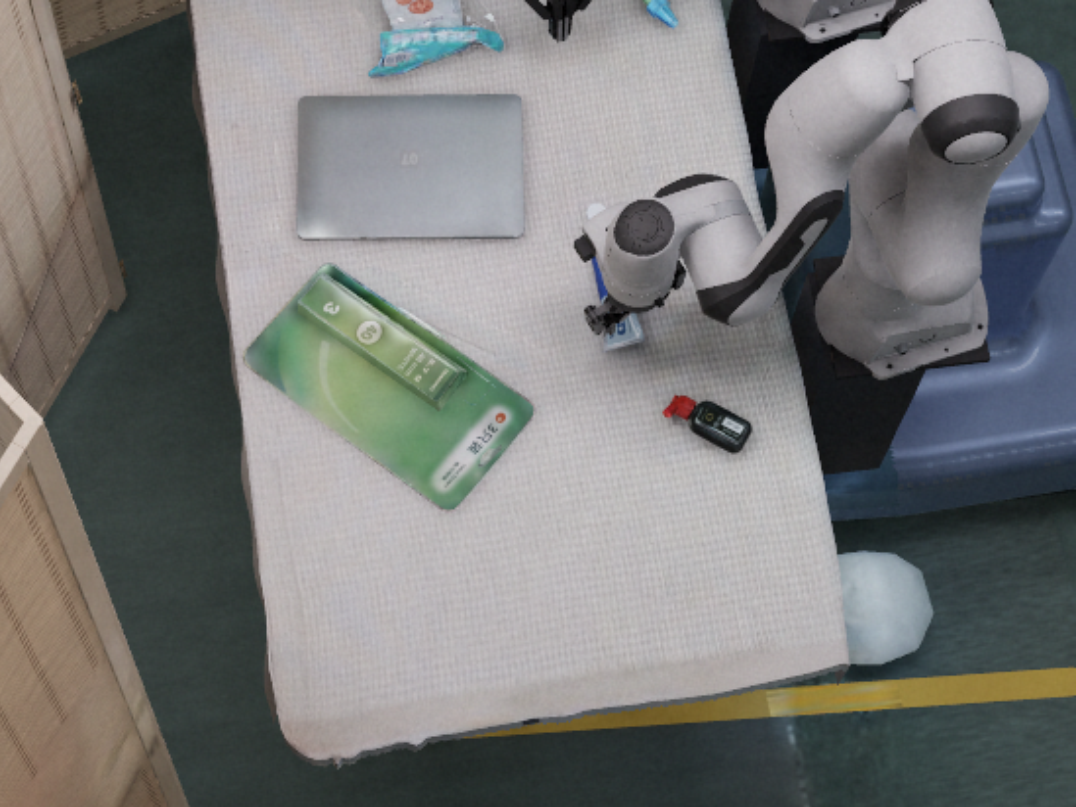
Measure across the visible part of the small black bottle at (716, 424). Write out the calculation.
Actual size ≈ 7.9 cm
Edges: (692, 412), (747, 440)
Size in the image = sqrt((747 - 692)^2 + (440 - 412)^2) = 62 px
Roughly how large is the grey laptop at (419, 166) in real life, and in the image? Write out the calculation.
Actual size ≈ 30.3 cm
Edges: (298, 168), (523, 165)
Size in the image = sqrt((523 - 298)^2 + (168 - 165)^2) = 225 px
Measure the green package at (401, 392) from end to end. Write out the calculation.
Actual size ≈ 35.6 cm
Edges: (283, 307), (497, 462)
Size in the image = sqrt((497 - 283)^2 + (462 - 307)^2) = 264 px
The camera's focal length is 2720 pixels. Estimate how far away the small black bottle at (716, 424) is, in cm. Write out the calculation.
Distance from the camera = focal length * actual size / size in the image = 2720 * 7.9 / 62 = 346.6 cm
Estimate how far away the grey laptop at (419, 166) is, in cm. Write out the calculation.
Distance from the camera = focal length * actual size / size in the image = 2720 * 30.3 / 225 = 366.3 cm
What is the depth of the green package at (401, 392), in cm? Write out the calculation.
Distance from the camera = focal length * actual size / size in the image = 2720 * 35.6 / 264 = 366.8 cm
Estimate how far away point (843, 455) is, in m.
3.893
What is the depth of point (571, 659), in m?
3.431
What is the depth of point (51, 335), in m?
4.145
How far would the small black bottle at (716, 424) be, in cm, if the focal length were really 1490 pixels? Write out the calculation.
Distance from the camera = focal length * actual size / size in the image = 1490 * 7.9 / 62 = 189.9 cm
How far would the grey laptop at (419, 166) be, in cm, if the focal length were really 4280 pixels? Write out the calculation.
Distance from the camera = focal length * actual size / size in the image = 4280 * 30.3 / 225 = 576.4 cm
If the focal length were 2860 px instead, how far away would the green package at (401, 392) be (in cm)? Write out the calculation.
Distance from the camera = focal length * actual size / size in the image = 2860 * 35.6 / 264 = 385.7 cm
